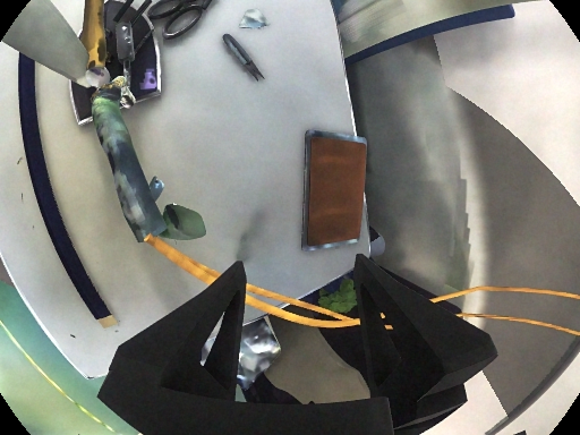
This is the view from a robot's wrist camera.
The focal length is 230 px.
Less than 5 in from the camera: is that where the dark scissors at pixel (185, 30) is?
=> No.
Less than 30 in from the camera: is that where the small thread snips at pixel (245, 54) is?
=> Yes.
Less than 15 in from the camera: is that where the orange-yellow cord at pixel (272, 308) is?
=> Yes.
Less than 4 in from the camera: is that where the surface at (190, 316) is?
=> Yes.
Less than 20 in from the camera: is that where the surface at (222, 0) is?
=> Yes.
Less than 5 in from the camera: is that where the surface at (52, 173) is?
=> No.
